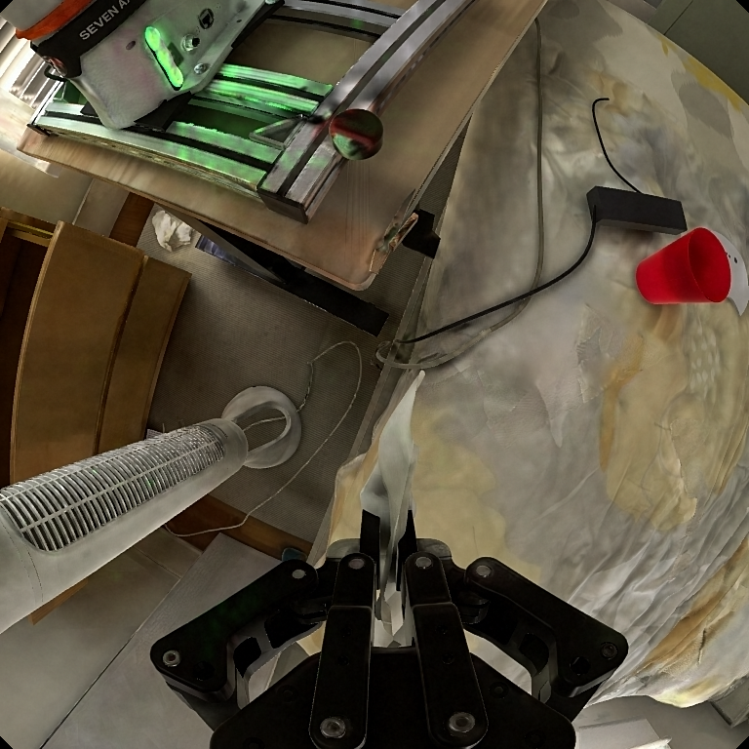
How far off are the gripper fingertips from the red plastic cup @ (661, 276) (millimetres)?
368
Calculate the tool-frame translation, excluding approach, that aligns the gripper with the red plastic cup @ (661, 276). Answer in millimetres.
300 to the right / 121 up
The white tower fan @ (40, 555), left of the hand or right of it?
left
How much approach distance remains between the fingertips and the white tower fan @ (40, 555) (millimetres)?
22
